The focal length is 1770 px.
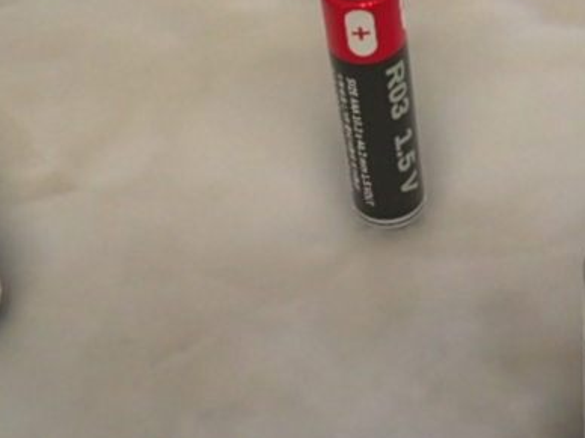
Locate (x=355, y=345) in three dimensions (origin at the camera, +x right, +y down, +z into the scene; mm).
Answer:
(8, 16, 229)

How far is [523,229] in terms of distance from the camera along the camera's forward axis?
0.238 m

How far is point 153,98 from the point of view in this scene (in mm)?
263

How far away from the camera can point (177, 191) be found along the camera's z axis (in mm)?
250

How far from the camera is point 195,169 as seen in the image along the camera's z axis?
253mm

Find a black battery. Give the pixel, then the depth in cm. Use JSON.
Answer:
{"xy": [373, 18], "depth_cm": 20.9}

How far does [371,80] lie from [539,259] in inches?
1.44

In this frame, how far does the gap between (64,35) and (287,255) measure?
59mm

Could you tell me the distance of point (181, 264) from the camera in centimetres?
24.2

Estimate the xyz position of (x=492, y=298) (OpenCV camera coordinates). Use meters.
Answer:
(0.026, 0.010, 0.231)

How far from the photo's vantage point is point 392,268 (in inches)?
9.31

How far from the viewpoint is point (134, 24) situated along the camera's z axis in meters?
0.274

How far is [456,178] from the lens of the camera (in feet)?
0.805

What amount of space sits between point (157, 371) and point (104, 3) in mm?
73
